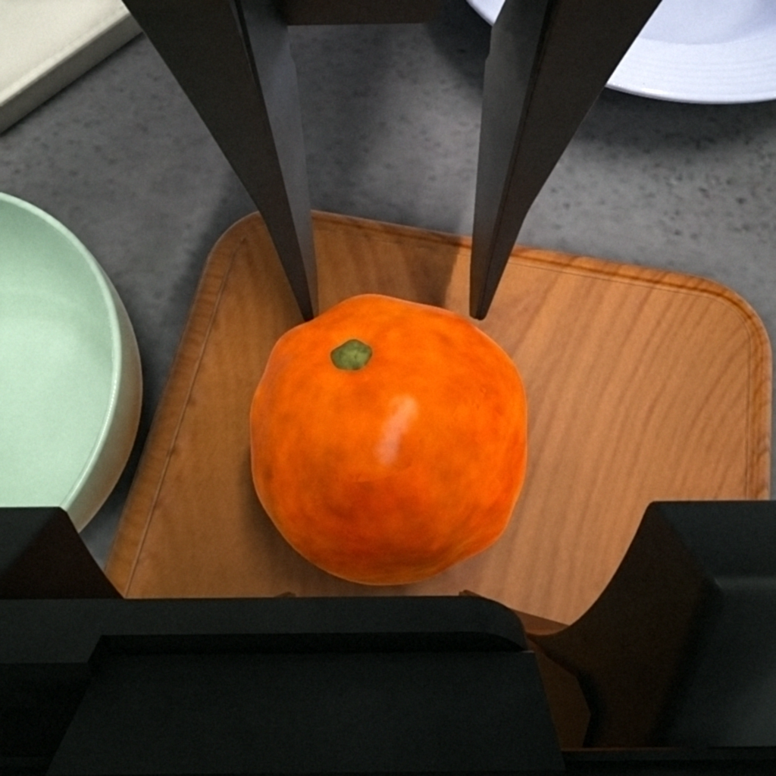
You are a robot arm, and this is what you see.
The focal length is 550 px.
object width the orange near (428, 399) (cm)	6.6
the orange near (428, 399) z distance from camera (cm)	11.6
